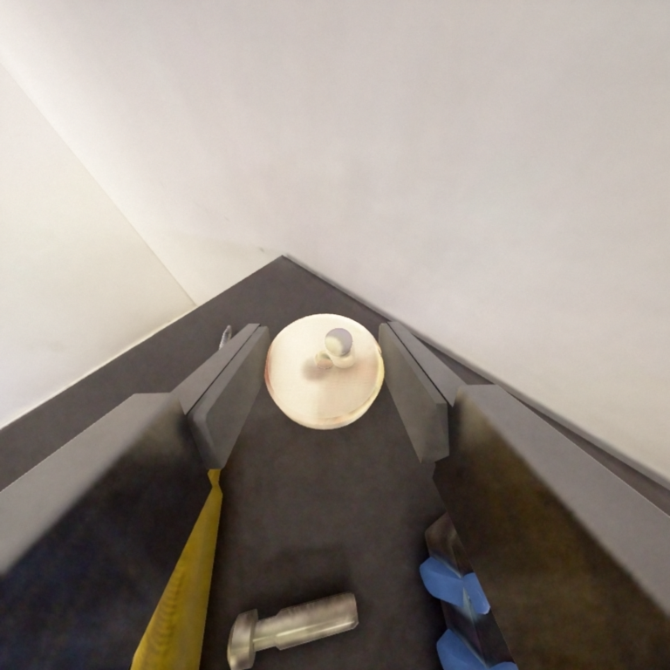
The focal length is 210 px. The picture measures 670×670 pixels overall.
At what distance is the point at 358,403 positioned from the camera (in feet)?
0.206

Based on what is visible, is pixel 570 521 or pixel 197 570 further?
pixel 197 570

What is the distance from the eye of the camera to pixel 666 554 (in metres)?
0.016

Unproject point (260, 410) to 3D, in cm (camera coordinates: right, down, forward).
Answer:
(-3.8, 3.8, 10.5)

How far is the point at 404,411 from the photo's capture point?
52 millimetres

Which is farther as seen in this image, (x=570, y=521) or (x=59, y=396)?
(x=59, y=396)

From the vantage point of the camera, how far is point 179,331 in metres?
0.131

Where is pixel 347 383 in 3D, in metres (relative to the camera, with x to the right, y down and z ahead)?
(0.004, 0.015, 0.066)

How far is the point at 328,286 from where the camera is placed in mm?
155

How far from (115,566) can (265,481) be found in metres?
0.076

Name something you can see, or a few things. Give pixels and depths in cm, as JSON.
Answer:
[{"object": "cream disc", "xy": [337, 388], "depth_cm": 6.5}, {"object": "thick metal bolt", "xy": [289, 632], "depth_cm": 6.2}]

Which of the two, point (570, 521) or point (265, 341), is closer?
point (570, 521)

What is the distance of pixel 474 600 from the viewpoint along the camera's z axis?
6.0 cm

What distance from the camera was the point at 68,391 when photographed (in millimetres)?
109

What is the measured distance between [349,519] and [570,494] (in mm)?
88

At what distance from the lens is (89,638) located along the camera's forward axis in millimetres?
21

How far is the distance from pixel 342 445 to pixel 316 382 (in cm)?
4.9

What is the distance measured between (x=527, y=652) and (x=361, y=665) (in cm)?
7.9
